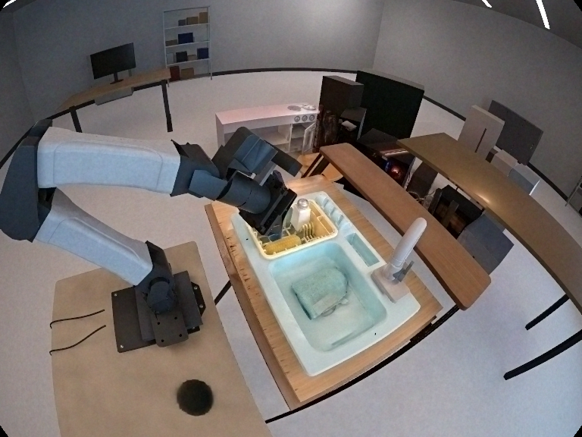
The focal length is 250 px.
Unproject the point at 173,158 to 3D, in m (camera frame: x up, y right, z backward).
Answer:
(0.072, -0.143, -0.270)

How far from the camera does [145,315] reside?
441 mm

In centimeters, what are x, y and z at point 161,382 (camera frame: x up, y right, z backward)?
(-32.4, -25.5, -36.3)

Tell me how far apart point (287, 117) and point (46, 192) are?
2.18 metres

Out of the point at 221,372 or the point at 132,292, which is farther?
the point at 132,292

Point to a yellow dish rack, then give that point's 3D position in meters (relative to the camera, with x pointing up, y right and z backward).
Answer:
(317, 221), at (-0.008, 0.062, -0.565)

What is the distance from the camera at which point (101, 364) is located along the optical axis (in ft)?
1.16

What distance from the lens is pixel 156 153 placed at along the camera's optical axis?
259 mm

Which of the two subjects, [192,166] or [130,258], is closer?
[192,166]

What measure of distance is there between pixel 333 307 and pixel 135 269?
14.95 inches

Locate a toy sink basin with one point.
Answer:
[364,318]

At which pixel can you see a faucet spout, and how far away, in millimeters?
[409,235], 311 millimeters

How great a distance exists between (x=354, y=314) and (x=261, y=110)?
7.095 ft

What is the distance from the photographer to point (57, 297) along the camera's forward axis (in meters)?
0.43

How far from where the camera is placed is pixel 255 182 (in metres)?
0.41

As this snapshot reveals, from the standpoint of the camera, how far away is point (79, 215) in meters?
0.25

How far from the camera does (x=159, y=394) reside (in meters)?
0.34

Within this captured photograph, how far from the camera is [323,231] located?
0.55m

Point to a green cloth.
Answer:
[319,300]

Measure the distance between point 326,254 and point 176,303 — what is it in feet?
1.15

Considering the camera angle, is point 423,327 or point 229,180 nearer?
point 229,180
